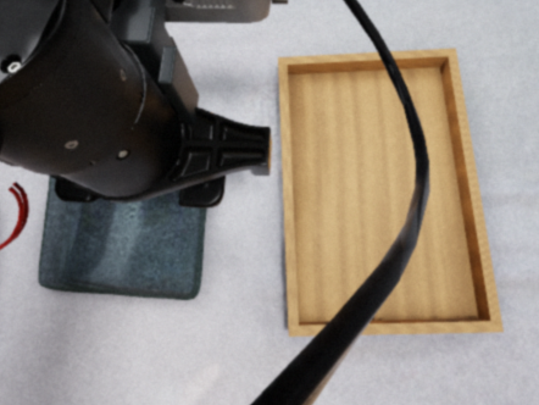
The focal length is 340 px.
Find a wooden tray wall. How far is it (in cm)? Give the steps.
Position in the image: (465, 148)
Opposite edges: (446, 58), (490, 320)
Apparent size = sqrt((490 - 446)**2 + (320 - 58)**2) = 266 px
Actual size ~ 22.2 cm
Depth = focal length * actual size / apparent size = 340 * 22.2 / 266 = 28.4 cm
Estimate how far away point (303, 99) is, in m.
0.323
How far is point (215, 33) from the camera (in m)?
0.354
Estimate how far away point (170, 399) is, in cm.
28.1
